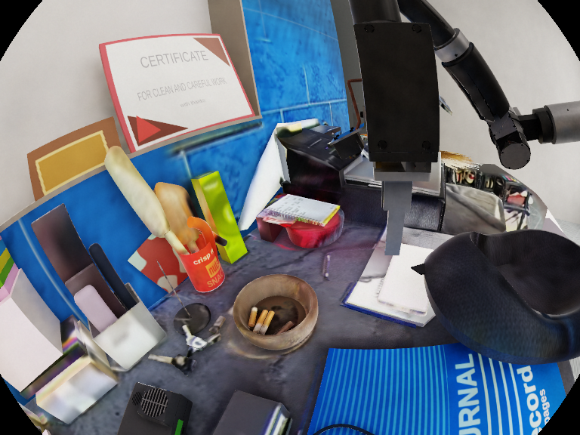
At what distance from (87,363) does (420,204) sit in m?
0.603

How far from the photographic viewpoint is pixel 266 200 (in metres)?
0.512

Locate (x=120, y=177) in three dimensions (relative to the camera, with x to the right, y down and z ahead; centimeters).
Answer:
(-23.3, -5.6, 24.8)

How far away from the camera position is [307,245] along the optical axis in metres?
0.436

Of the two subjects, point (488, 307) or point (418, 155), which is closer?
point (418, 155)

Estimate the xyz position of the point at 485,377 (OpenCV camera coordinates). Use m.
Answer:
(0.197, 0.162, 0.126)

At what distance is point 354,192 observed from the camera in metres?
0.463

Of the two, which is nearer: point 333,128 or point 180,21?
point 180,21

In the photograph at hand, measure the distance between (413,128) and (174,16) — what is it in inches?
24.21

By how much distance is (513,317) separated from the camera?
0.124m

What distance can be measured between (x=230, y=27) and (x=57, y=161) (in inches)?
19.12

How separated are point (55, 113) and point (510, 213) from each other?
2338 millimetres

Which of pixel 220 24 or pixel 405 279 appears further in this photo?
pixel 220 24

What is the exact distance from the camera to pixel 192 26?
15.60 inches

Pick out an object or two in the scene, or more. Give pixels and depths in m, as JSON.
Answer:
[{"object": "black printer", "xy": [301, 169], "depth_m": 0.505}, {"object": "brown ashtray", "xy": [297, 303], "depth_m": 0.309}, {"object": "red cup", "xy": [203, 273], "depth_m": 0.350}]

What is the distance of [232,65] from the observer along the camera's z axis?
17.57 inches

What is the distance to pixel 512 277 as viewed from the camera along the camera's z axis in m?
0.225

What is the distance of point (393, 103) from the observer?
10.5 centimetres
